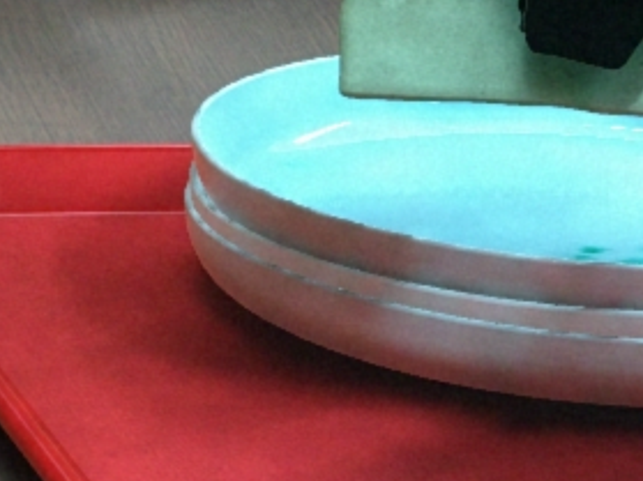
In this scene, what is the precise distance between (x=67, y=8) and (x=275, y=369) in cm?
35.8

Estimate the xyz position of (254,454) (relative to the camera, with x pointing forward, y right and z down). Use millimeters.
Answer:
(894, -14, 43)

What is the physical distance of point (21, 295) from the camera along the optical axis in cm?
99.0

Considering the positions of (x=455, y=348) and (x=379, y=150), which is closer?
(x=455, y=348)

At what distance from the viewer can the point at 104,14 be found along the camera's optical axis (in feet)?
4.215

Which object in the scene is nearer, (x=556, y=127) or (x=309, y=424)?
(x=309, y=424)

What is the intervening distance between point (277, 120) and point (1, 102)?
15.4 centimetres

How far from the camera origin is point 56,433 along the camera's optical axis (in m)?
0.898

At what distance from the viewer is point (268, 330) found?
3.211 feet

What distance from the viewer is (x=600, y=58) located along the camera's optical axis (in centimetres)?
72.9

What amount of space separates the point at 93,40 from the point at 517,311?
363 mm

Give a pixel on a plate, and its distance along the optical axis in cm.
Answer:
[349,321], 93.0 cm

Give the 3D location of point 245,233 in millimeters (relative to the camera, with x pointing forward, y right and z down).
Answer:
(951, -16, -1)

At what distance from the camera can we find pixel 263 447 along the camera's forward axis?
0.899m

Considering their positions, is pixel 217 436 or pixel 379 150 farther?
pixel 379 150

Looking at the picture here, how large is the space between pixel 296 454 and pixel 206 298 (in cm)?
10.9

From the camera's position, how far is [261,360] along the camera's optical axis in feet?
3.139

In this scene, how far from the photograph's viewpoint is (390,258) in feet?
3.023
